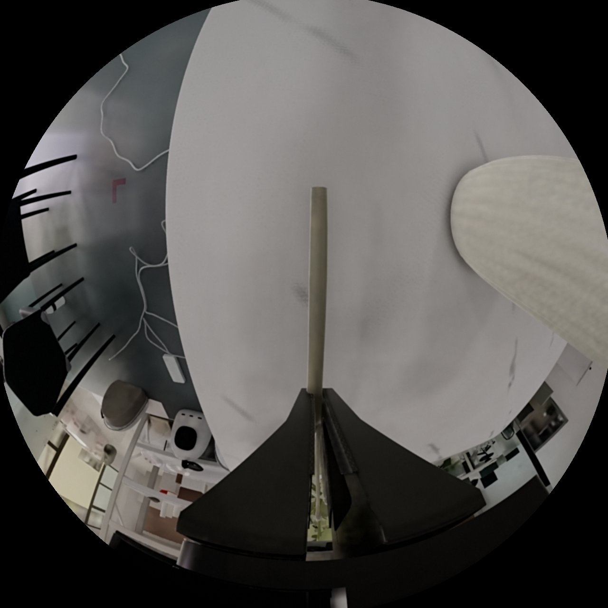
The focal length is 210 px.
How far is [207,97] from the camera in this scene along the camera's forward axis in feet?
0.252

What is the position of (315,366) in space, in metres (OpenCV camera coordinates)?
(0.004, 0.024, 0.079)

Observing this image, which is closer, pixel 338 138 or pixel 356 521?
pixel 356 521

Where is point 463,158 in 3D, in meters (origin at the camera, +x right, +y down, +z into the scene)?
(0.112, -0.102, 0.095)

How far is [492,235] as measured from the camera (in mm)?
73

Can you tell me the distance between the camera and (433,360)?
17.4 centimetres

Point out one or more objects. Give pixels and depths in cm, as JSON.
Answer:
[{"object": "dining chair", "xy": [68, 247], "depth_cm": 65.9}, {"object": "gray hard shell backpack", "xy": [128, 397], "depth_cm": 113.6}]

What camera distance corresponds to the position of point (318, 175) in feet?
0.347

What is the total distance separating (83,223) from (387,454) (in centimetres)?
149.5

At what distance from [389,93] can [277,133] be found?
0.253 feet

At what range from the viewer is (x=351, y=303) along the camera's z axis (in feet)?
0.469

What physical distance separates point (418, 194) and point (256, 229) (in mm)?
104

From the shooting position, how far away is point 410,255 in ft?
0.421

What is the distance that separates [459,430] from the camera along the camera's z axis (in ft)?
0.874

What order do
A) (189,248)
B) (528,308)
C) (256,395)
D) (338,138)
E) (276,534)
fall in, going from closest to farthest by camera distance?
(276,534) → (528,308) → (338,138) → (189,248) → (256,395)

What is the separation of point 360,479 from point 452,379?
0.754ft

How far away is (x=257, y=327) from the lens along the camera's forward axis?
14.9 centimetres

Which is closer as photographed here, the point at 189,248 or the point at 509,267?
the point at 509,267
